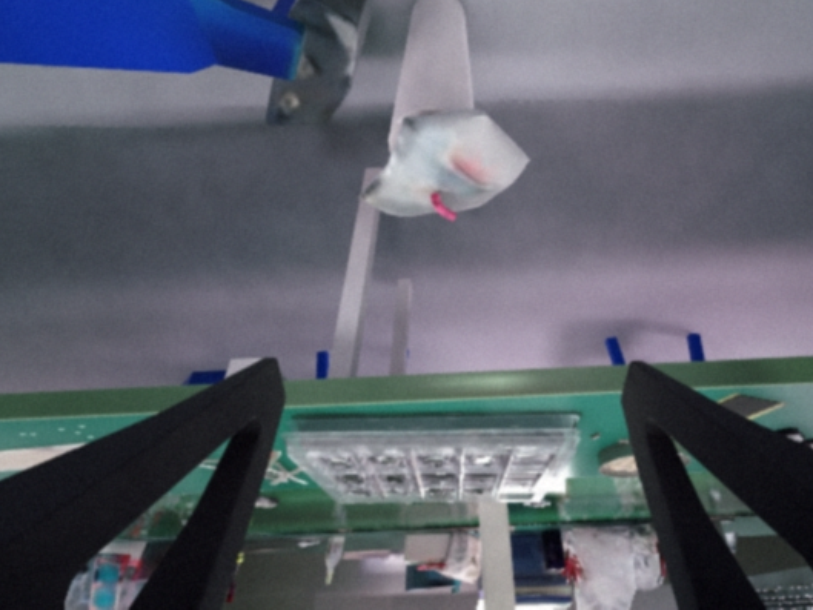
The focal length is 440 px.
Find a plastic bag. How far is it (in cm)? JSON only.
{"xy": [469, 174], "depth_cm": 54.7}
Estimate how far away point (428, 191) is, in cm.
56.8
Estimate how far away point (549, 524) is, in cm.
103.1
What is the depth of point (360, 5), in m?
0.647
